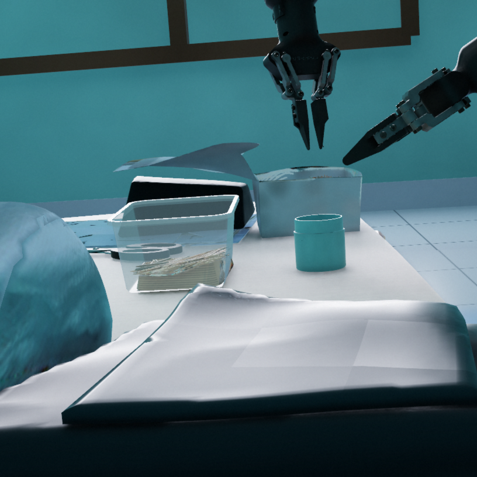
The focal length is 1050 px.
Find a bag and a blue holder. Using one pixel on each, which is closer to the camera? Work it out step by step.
Bag: pixel (262, 368), depth ~ 57.6 cm
Blue holder: pixel (320, 234), depth ~ 104.9 cm
Depths: 57.6 < 104.9
Closer: bag
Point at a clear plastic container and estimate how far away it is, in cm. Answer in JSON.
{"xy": [185, 240], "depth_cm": 99.5}
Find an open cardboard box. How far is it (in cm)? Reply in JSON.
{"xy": [300, 192], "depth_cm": 129.6}
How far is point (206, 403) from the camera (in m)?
0.522
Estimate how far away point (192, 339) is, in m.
0.642
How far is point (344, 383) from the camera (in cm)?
53.8
